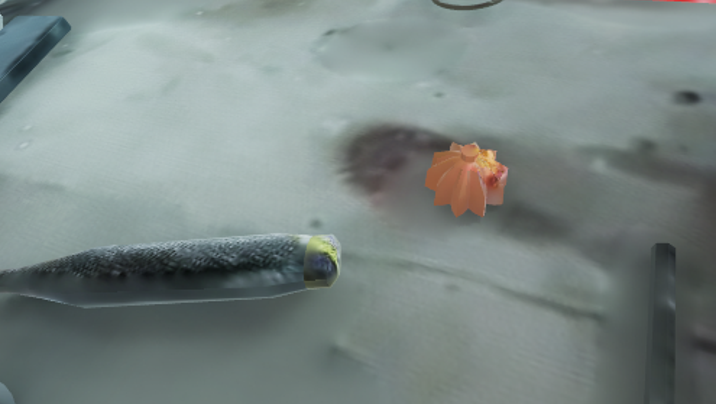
depth of pixel (224, 277)
Report lengths in inches. Use a full sentence.

From the lens, pixel (224, 277) is about 4.4 inches away.

Which is the more faraway one, pixel (162, 300) or pixel (437, 199)? Use a full sentence.

For pixel (162, 300) versus pixel (437, 199), the deeper object is pixel (437, 199).

Find the distance between pixel (324, 251) and the camera. Report lengths in inches. Use a full sentence.

Pixel (324, 251) is at a depth of 4.5 inches.

